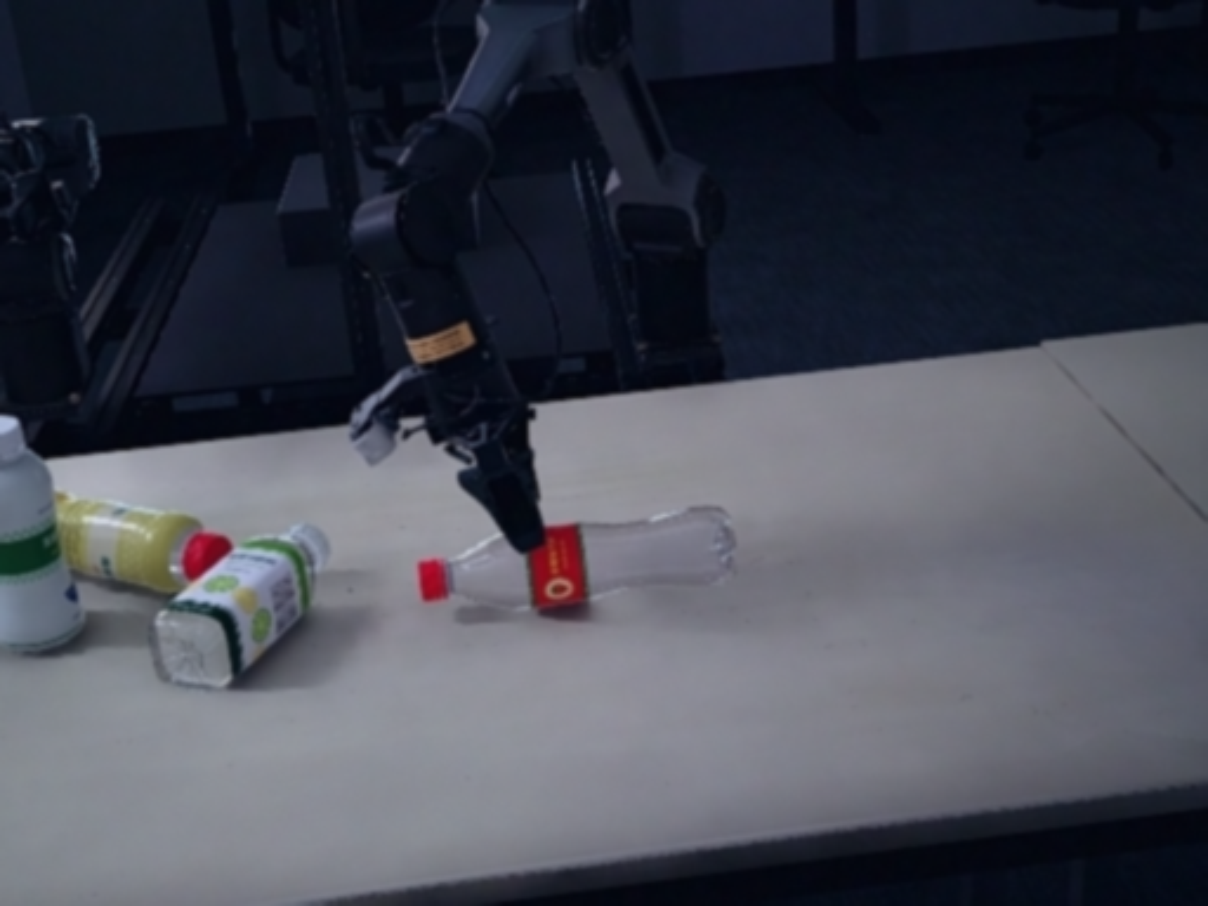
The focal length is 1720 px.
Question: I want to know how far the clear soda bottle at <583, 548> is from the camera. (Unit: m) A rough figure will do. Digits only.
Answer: 1.2

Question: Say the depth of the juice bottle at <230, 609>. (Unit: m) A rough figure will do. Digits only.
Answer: 1.2

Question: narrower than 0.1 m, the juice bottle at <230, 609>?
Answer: yes

